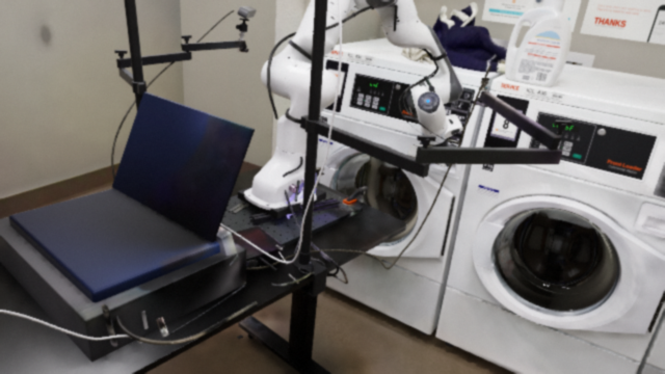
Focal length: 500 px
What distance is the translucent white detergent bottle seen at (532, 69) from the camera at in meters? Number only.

1.64

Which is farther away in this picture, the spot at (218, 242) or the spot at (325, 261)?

spot at (325, 261)

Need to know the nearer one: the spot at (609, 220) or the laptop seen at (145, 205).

laptop seen at (145, 205)

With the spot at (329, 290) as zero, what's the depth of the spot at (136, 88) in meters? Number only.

-1.12

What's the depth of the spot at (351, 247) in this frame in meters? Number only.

1.36

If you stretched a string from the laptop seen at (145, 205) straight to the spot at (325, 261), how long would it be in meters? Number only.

0.46

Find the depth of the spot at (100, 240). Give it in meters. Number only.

1.07

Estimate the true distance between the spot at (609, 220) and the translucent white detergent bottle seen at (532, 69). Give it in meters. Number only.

0.54

